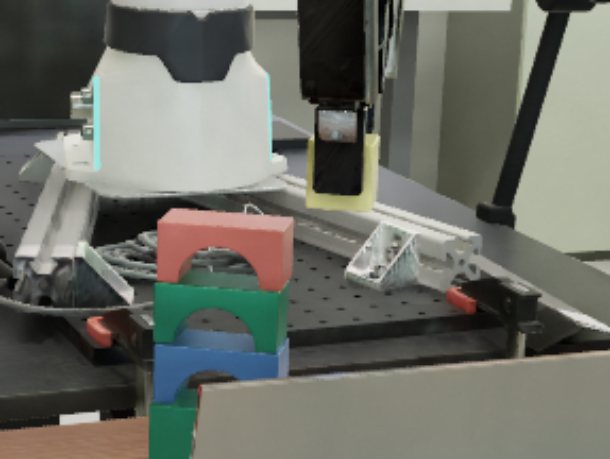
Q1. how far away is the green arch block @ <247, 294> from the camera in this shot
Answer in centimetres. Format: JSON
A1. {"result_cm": 75.7}

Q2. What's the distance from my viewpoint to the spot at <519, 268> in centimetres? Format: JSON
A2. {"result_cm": 132.2}

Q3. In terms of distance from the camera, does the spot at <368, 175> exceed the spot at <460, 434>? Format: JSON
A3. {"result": true}

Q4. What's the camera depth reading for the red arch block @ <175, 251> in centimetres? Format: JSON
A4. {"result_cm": 76.0}

